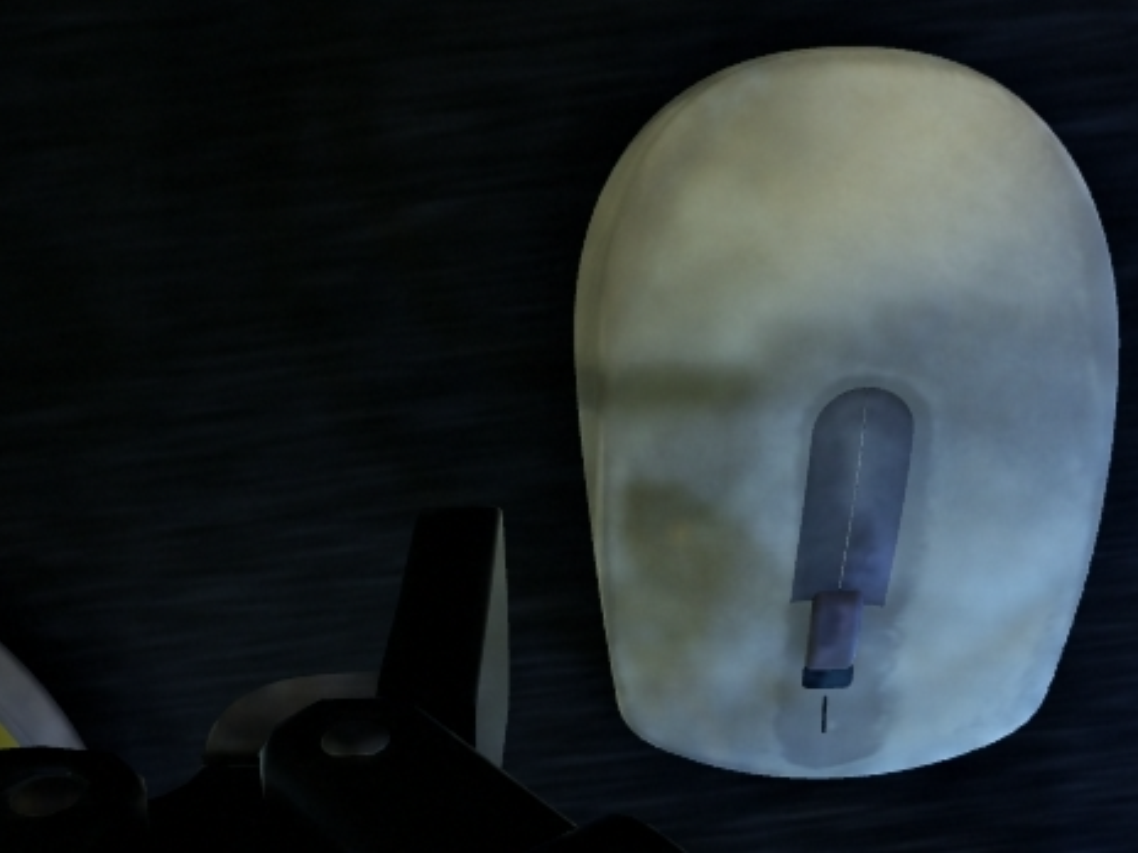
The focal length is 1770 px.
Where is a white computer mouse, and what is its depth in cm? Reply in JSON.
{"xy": [903, 231], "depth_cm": 18.4}
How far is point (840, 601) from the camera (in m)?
0.198
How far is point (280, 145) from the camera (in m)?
0.210
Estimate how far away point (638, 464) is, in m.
0.194
